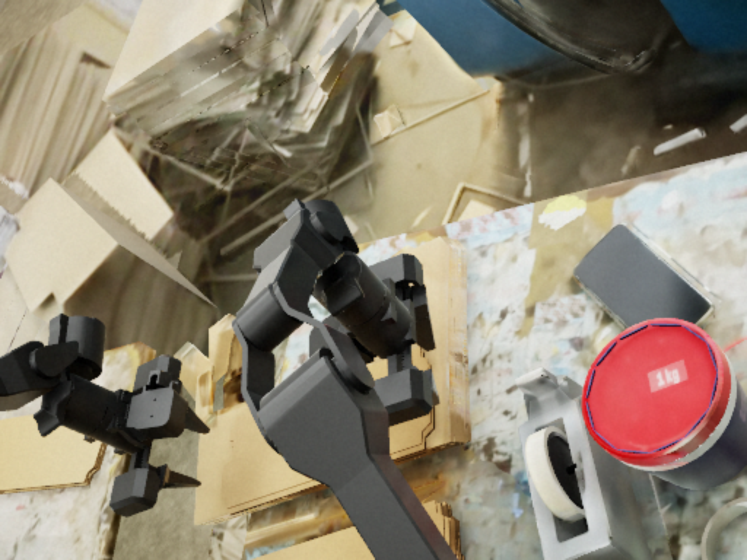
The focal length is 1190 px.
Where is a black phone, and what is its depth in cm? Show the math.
Pixel: (616, 276)
Opposite edges: (618, 319), (668, 262)
Apparent size = √((668 - 618)² + (319 - 262)²) = 76 px
Actual size ≈ 7.5 cm
Distance from the camera = focal length × actual size / apparent size = 1190 × 7.5 / 76 = 117.4 cm
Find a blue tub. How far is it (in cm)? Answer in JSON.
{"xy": [703, 470], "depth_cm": 100.9}
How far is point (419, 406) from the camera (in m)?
1.123
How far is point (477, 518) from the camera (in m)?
1.201
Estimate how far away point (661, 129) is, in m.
2.259
